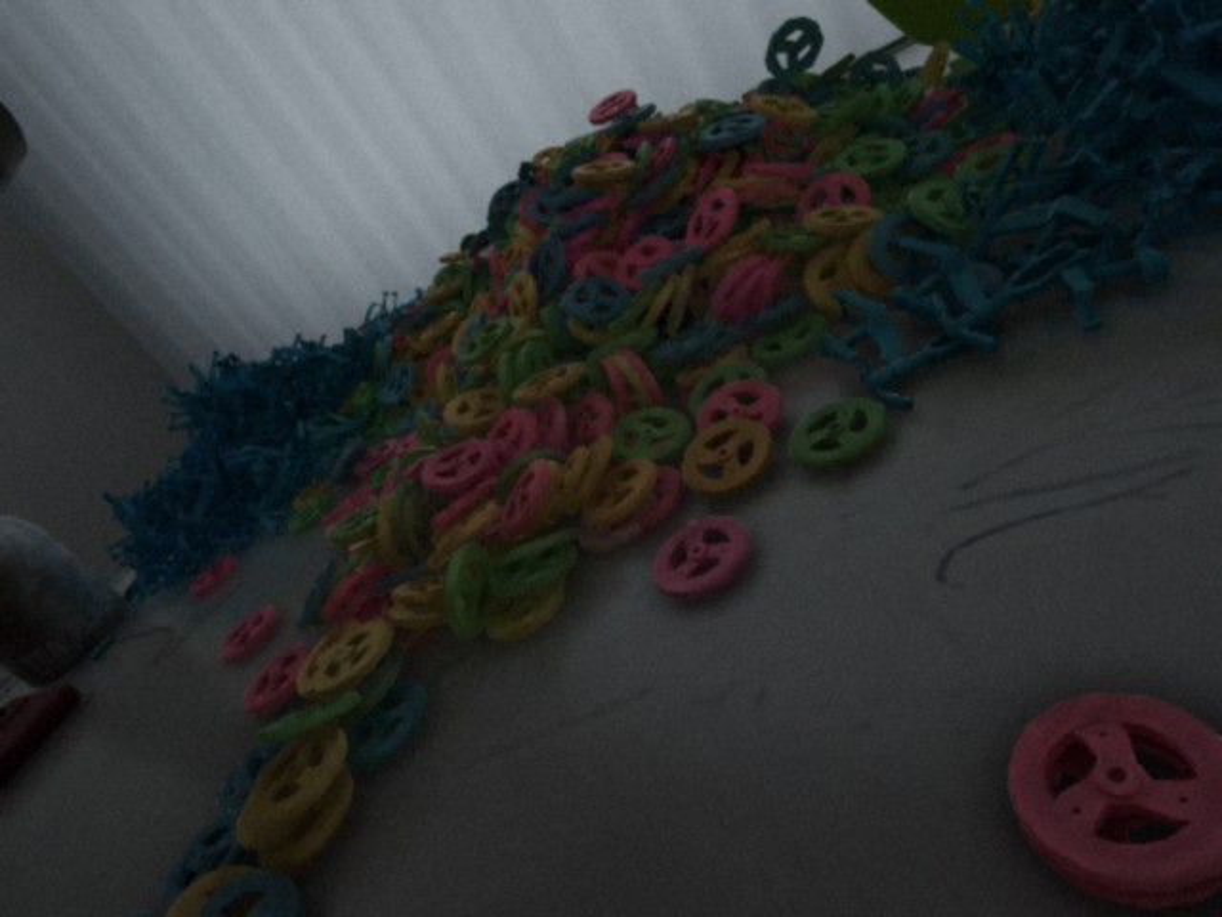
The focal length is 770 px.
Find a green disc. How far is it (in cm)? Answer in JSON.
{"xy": [806, 459], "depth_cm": 22.4}
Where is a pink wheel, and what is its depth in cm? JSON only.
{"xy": [1200, 803], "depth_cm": 10.6}
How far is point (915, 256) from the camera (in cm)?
26.4
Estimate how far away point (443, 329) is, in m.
0.48
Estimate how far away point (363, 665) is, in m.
0.23
